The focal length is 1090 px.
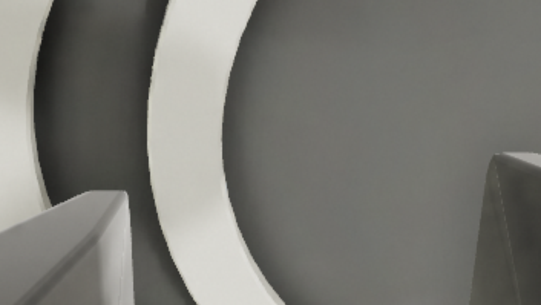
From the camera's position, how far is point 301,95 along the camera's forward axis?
0.095m

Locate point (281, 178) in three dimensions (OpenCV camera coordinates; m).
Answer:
(0.001, 0.002, 0.099)

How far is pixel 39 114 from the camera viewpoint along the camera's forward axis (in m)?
0.095

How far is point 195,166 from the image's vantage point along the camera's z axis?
0.094 meters

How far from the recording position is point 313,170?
9.9cm

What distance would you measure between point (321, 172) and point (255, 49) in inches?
0.52

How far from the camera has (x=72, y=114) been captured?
3.74 inches

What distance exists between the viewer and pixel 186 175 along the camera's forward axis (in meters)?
0.095

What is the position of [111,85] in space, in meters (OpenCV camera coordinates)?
(-0.014, -0.006, 0.094)

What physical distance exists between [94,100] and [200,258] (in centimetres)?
1.7

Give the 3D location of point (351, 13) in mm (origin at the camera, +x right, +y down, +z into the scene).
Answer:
(7, -12, 92)

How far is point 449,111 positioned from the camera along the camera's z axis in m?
0.097

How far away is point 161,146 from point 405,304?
30mm

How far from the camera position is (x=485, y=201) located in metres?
0.070

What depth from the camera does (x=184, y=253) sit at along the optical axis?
0.098 metres
